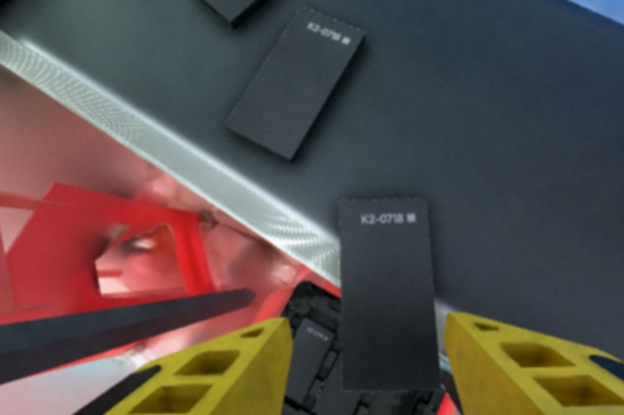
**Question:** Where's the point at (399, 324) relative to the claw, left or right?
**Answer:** right

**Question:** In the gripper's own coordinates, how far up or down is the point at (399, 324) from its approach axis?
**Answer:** 0.026 meters down

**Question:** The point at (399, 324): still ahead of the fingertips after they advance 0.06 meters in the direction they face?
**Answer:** nope

